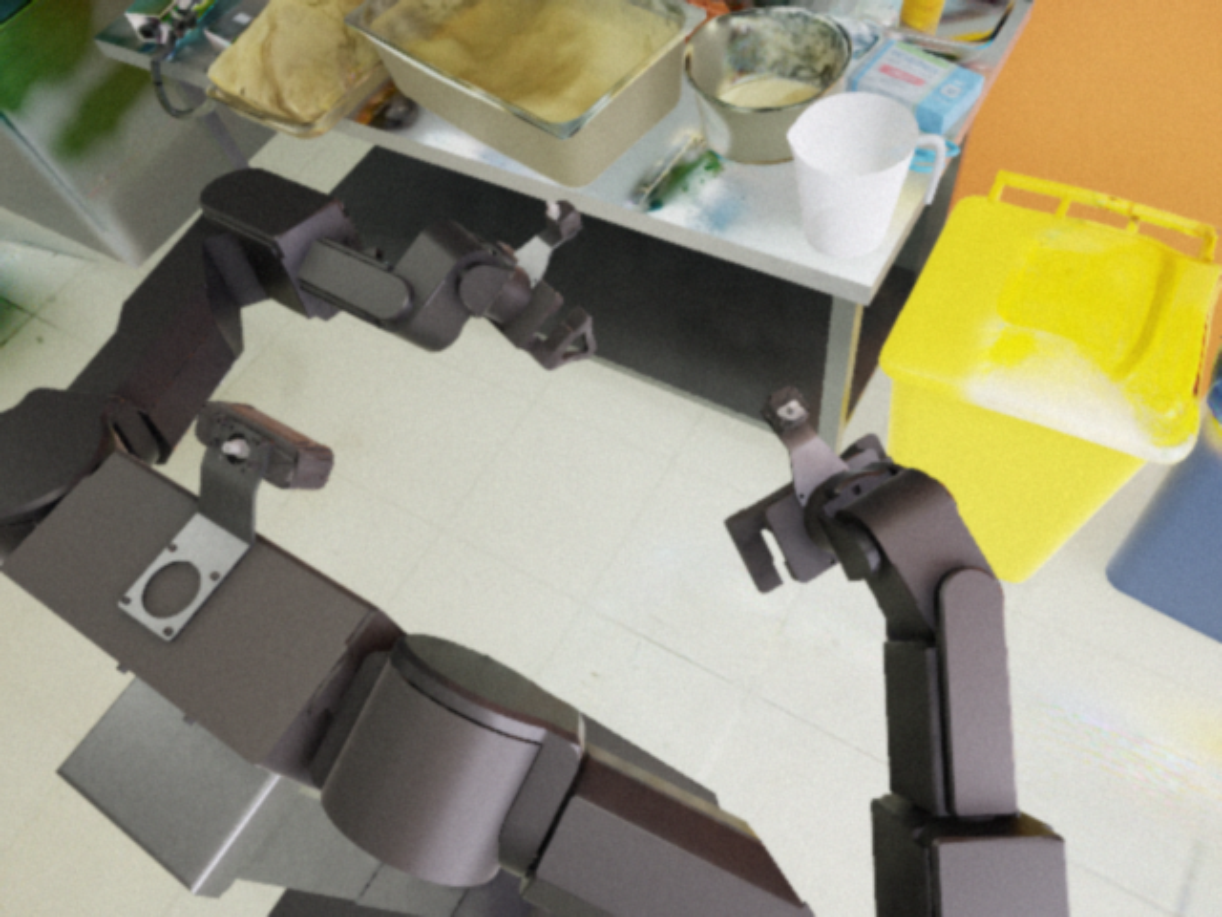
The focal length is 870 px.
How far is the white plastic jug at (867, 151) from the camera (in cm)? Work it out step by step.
True size: about 19.2 cm
Opposite edges: (857, 91), (883, 240)
Apparent size = sqrt((883 - 857)^2 + (240 - 91)^2) = 151 px
Depth = focal length * true size / apparent size = 870 * 19.2 / 151 = 110.6 cm
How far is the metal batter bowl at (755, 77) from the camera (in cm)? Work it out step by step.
True size: about 24.3 cm
Opposite edges: (764, 7), (776, 164)
Apparent size = sqrt((776 - 764)^2 + (164 - 7)^2) = 157 px
Depth = focal length * true size / apparent size = 870 * 24.3 / 157 = 134.7 cm
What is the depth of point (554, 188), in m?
1.349
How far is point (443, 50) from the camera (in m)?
1.455
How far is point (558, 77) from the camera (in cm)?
142.4
